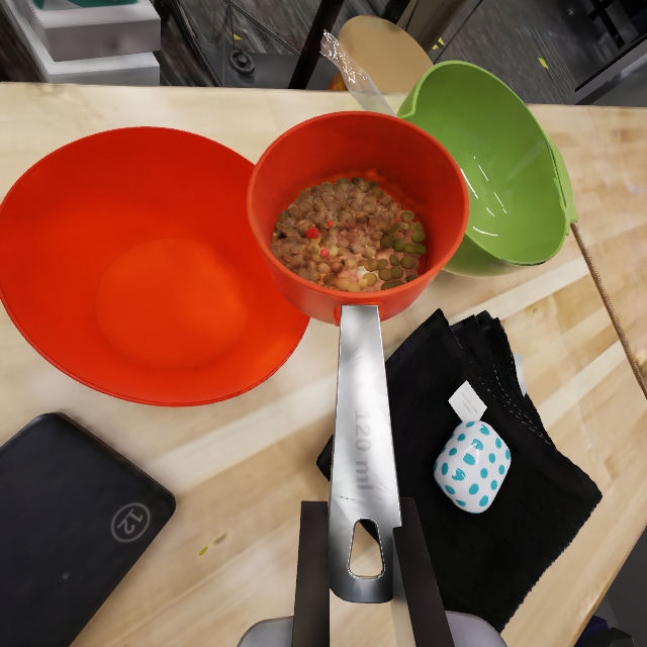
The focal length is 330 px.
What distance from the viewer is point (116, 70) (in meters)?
1.09

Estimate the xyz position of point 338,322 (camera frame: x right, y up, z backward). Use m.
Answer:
(0.004, 0.000, -0.101)

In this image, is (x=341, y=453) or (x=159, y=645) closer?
(x=341, y=453)

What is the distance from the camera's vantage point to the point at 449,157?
0.11 m

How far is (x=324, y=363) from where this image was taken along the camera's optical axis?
0.27m

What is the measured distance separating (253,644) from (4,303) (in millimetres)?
141

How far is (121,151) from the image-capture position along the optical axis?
0.544 feet

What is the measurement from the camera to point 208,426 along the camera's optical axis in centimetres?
22.2

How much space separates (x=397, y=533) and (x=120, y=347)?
0.641ft

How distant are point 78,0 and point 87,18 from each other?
0.06 meters

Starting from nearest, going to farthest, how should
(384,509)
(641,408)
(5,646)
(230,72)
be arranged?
(384,509) → (5,646) → (641,408) → (230,72)

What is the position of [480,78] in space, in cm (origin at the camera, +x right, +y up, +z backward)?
(14.2, 22.2, -29.8)

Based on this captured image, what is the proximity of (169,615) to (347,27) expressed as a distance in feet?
3.63

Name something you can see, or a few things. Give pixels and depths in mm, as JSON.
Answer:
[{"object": "red measuring cup", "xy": [395, 168], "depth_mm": 135}]

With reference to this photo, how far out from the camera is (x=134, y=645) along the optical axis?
0.600 ft

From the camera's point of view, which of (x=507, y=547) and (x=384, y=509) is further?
(x=507, y=547)

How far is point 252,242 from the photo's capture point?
0.757 ft

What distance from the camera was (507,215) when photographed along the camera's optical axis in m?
0.35
